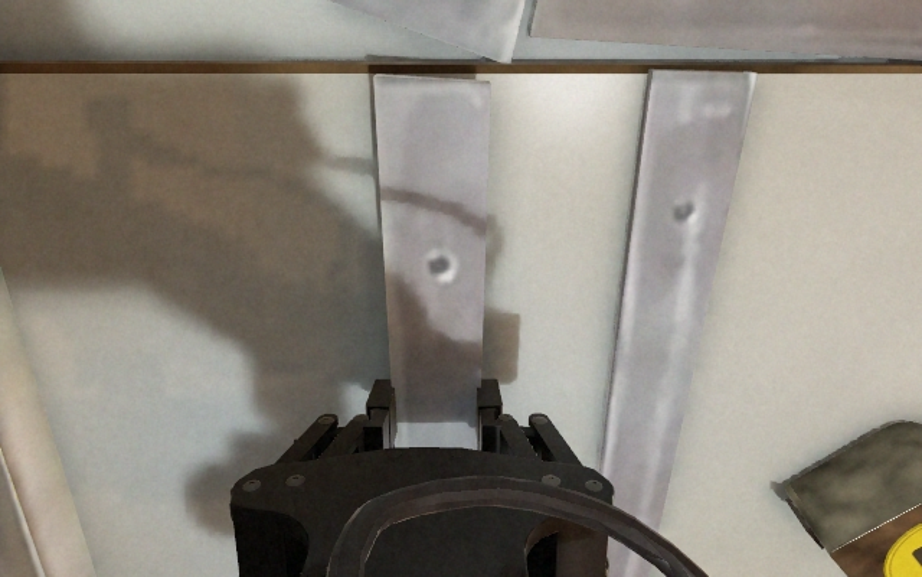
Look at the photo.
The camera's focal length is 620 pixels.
[request] Tell me the horizontal and vertical moves to align the end effector with the loose metal bar @ [636, 443].
[reply] 75mm to the right and 25mm down
[request] Distance the end effector must still advance to draw even with the loose metal bar @ [636, 443]?
[reply] approximately 19mm
